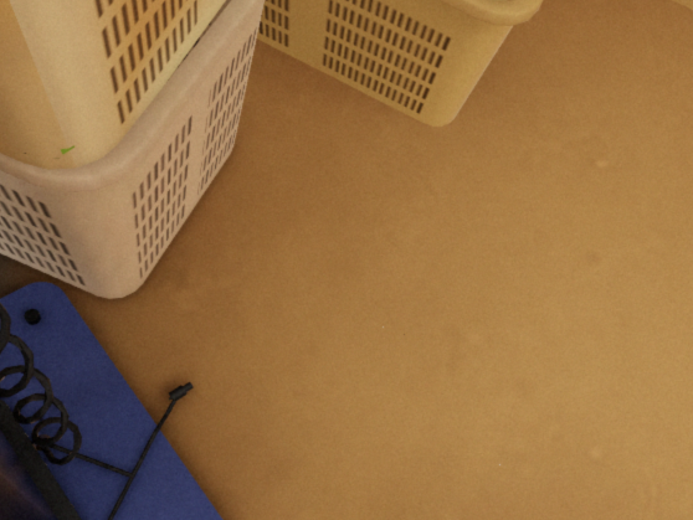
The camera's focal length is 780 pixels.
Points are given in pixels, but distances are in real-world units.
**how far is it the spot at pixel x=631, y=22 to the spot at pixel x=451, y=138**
47.8 cm

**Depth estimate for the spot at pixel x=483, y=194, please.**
115.7 cm

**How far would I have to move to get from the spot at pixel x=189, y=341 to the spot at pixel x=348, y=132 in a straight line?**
39.3 cm

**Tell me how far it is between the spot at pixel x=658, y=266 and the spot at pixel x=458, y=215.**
32.0 cm

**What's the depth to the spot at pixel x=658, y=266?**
114.0 cm

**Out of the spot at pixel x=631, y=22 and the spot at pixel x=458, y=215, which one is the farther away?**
the spot at pixel x=631, y=22

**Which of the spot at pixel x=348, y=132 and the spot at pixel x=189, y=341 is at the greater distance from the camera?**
the spot at pixel x=348, y=132

